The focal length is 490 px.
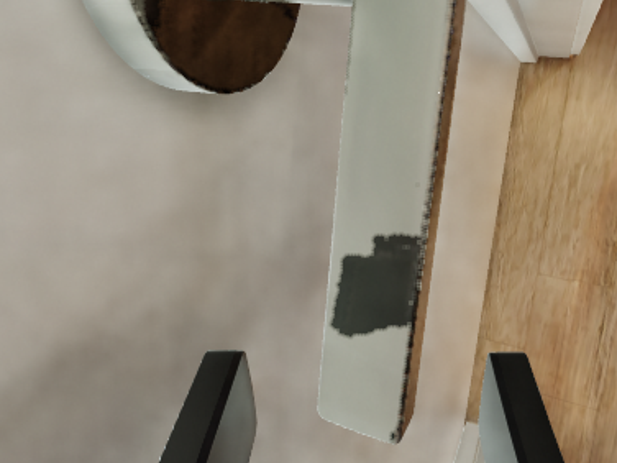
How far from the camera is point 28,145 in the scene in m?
0.094

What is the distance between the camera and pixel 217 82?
0.116 metres

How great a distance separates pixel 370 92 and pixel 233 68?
0.039m

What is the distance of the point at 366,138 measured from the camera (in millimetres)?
101

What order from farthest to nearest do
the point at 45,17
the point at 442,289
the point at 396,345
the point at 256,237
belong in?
the point at 442,289 → the point at 256,237 → the point at 396,345 → the point at 45,17

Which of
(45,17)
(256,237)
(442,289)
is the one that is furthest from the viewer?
(442,289)

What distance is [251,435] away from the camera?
0.337ft

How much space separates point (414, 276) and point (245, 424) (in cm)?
4.2

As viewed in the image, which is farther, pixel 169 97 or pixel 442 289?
pixel 442 289

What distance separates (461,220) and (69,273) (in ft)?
1.685

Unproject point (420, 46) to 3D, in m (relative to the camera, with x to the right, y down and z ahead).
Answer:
(0.022, -0.036, 0.090)

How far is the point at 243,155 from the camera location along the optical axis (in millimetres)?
152

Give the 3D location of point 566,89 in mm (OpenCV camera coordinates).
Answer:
(503, -275, 870)

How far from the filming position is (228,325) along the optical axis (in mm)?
167

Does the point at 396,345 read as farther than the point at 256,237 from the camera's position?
No

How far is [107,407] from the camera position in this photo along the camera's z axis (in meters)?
0.129

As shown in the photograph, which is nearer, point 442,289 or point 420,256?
point 420,256

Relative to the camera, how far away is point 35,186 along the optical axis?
0.321 feet

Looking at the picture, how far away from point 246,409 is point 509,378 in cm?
4.8

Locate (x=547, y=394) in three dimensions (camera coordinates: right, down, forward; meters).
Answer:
(0.510, 0.343, 1.033)

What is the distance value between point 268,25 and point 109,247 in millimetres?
67

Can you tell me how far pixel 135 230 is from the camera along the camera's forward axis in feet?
0.400

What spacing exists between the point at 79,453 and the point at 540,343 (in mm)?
1057
